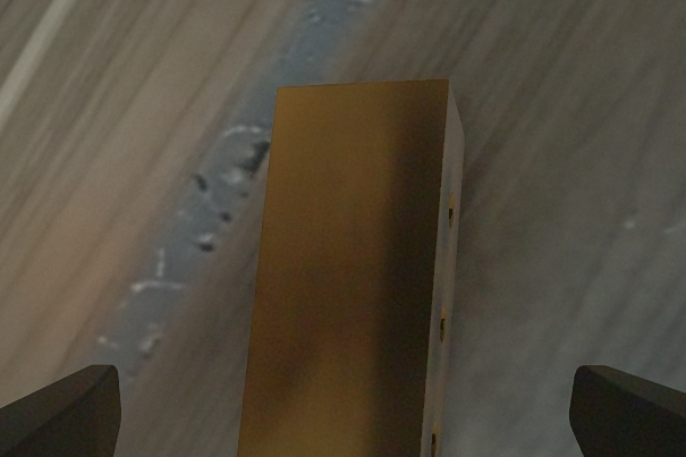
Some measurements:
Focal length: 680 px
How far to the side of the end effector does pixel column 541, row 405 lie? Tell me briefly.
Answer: Close to 54 millimeters to the right.
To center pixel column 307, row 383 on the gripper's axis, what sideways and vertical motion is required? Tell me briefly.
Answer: Move 4 millimeters to the left and 16 millimeters down.
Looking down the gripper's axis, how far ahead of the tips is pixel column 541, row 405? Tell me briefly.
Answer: 51 millimeters along the approach axis.
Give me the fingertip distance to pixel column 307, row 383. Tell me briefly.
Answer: Around 38 millimeters to pixel column 307, row 383.
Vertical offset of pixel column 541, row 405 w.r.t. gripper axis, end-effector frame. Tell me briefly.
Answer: Estimate: 29 millimeters down.
